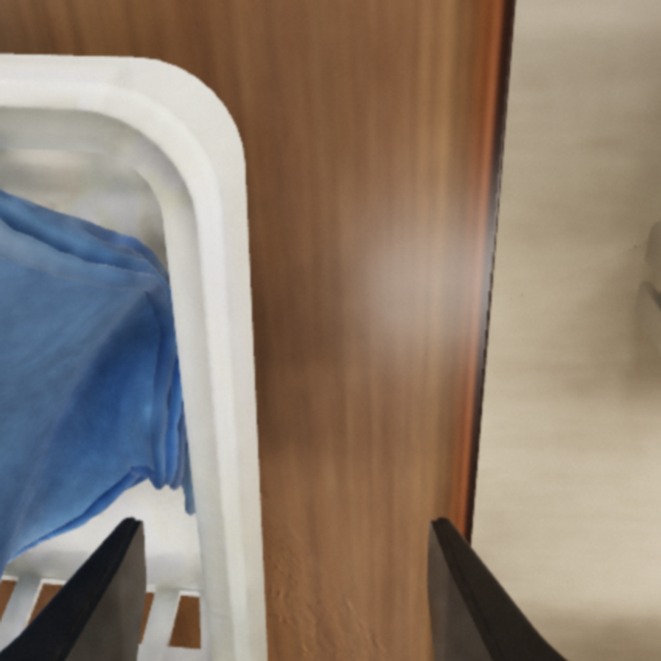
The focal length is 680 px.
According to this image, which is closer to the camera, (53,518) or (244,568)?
(244,568)

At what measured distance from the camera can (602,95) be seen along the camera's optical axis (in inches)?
8.82

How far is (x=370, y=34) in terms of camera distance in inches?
3.83

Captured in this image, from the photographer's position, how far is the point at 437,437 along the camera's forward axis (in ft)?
0.440

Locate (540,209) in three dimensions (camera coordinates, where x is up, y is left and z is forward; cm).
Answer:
(4.4, -7.5, 24.5)

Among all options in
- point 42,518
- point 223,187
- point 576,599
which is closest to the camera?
point 223,187

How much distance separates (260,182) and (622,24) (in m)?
0.162

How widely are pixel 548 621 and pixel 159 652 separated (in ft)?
0.880

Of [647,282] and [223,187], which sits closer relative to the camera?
[223,187]

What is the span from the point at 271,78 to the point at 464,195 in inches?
1.39

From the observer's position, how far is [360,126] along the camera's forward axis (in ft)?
0.342

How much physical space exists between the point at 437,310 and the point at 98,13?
72mm

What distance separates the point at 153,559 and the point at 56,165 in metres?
0.092

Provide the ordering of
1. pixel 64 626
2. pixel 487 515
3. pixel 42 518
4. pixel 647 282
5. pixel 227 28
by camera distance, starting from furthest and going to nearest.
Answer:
pixel 487 515 > pixel 647 282 > pixel 42 518 > pixel 227 28 > pixel 64 626

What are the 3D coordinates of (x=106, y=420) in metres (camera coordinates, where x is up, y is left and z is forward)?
(-0.016, 0.040, 0.119)

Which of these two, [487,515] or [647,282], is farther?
[487,515]

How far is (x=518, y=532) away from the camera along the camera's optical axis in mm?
327

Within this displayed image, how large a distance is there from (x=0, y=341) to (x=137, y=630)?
51 millimetres

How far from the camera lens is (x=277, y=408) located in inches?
5.24

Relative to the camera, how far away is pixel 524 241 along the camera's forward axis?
25.2cm

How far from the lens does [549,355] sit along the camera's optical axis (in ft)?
0.905

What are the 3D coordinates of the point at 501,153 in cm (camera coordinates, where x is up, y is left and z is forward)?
(2.7, -2.6, 10.5)

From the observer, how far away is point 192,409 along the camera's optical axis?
2.55 inches
